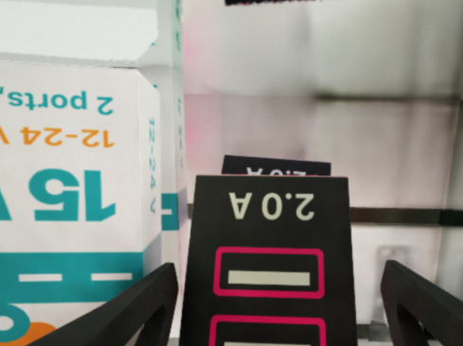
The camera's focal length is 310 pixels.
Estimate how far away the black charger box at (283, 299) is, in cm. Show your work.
True size: about 6.2 cm
Edges: (182, 299), (355, 299)
Size in the image = 355 - 182 = 173 px
Distance from the camera = focal length * true size / size in the image = 310 * 6.2 / 173 = 11.1 cm
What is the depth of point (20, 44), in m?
0.12
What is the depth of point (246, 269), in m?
0.12
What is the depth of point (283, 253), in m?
0.12
